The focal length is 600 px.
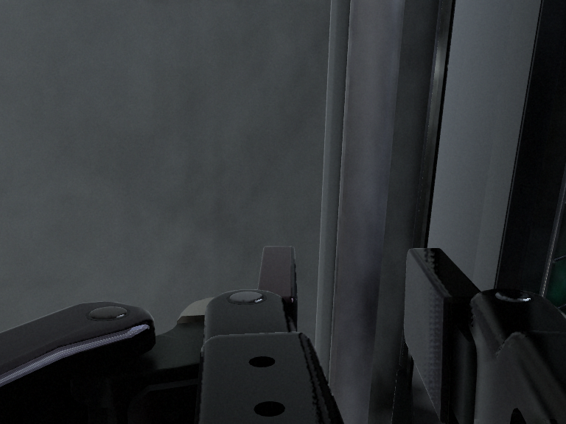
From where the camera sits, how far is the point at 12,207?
0.217m

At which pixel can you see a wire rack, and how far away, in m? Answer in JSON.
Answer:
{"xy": [565, 185], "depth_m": 0.252}

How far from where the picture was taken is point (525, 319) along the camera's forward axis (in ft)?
0.255

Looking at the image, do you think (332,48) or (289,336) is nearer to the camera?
(289,336)

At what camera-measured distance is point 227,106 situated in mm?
249

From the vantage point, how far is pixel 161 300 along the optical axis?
10.34 inches

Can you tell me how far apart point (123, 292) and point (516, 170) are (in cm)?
18.2

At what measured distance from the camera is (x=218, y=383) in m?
0.053

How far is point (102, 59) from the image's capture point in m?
0.216

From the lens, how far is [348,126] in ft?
0.352

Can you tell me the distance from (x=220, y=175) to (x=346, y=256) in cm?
14.8

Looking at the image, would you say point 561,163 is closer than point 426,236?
No

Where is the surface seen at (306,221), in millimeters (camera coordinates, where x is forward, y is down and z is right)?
(292, 5, 11)

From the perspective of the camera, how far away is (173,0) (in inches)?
8.78

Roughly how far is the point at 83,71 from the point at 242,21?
0.216ft

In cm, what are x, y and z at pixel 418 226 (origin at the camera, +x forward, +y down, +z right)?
(30.5, 0.7, 6.9)

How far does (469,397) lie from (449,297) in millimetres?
16
